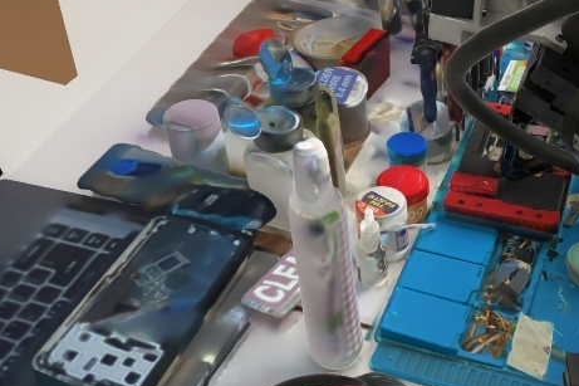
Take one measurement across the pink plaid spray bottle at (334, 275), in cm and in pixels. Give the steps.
Real span: about 3.4 cm
Edge pixels: (299, 281), (354, 273)
Apparent span = sqrt((354 - 299)^2 + (281 - 273)^2) = 56 px
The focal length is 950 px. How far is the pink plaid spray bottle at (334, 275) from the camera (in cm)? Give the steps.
Distance = focal length * real span / apparent span = 950 * 3.4 / 56 = 57.7 cm
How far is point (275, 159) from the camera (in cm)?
68.7
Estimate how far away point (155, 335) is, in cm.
62.1
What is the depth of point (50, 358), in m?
0.616
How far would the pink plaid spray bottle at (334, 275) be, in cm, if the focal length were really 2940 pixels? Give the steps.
Distance = focal length * real span / apparent span = 2940 * 3.4 / 56 = 178.5 cm
